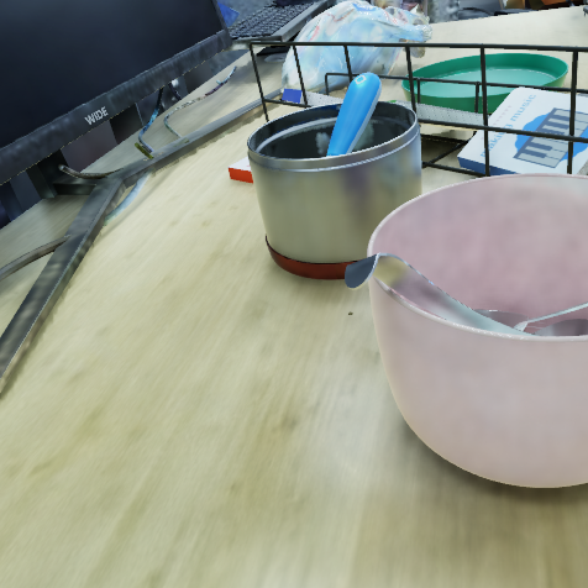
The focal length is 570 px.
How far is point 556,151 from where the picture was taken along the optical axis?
1.448 ft

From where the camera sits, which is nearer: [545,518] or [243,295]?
[545,518]

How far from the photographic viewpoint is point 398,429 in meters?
0.27

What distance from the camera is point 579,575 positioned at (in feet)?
0.65

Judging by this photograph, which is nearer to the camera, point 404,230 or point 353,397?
point 404,230

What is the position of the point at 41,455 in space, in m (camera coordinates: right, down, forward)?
(-0.128, 0.082, 0.293)

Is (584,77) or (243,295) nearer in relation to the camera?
(243,295)

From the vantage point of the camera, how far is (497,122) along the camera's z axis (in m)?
0.49

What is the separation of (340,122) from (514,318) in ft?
0.62

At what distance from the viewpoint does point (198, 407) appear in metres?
0.30

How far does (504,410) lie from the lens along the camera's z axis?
0.19 metres

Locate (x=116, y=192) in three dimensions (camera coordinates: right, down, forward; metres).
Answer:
(-0.175, -0.101, 0.571)

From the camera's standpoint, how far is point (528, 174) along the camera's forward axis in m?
0.27

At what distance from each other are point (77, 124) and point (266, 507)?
16.71 inches

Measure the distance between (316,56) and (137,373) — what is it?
0.57 m

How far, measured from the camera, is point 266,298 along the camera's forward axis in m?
0.38

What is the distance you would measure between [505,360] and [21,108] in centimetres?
45.6
